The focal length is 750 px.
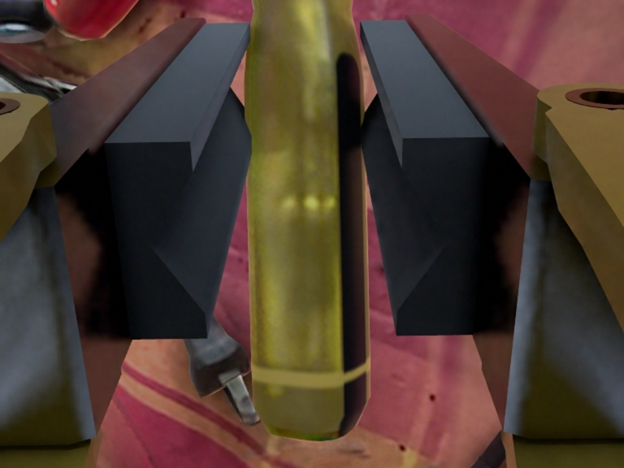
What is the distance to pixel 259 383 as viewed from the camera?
129 millimetres

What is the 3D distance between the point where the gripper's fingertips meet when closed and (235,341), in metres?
0.120

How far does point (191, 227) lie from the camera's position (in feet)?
0.265

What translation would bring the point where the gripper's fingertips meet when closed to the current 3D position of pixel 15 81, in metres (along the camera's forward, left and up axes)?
(0.120, 0.098, 0.025)

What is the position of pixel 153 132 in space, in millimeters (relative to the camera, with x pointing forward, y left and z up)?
(68, 14, 9)

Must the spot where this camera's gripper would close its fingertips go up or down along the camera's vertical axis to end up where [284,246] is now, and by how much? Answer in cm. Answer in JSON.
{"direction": "down", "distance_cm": 2.8}

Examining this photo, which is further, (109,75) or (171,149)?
(109,75)

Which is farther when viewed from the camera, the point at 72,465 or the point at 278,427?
the point at 278,427

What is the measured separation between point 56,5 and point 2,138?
191mm

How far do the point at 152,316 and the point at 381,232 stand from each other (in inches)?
1.18

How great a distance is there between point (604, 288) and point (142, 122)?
4.8 cm

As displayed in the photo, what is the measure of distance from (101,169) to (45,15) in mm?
187

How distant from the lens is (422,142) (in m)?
0.065

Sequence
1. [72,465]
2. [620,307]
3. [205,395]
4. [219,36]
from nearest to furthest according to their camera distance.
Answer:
[620,307], [72,465], [219,36], [205,395]

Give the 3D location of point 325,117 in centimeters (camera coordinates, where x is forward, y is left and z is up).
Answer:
(12.1, -0.2, 1.9)

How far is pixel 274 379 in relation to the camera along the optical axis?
127 mm

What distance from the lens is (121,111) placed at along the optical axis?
0.237 ft

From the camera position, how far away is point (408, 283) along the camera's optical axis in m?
0.073

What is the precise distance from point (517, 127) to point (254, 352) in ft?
0.250

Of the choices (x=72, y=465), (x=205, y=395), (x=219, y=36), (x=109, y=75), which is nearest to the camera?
(x=72, y=465)

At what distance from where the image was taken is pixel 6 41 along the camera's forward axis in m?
0.241

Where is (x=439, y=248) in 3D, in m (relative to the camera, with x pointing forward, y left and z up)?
(0.070, -0.012, -0.001)

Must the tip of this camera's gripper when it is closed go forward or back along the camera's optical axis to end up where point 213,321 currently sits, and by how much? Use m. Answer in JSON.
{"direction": "forward", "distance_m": 0.103}

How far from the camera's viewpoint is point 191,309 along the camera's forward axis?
0.072 meters

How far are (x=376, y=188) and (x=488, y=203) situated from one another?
3.6 centimetres

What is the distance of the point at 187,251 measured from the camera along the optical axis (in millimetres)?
76

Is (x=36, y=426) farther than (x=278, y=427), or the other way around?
(x=278, y=427)
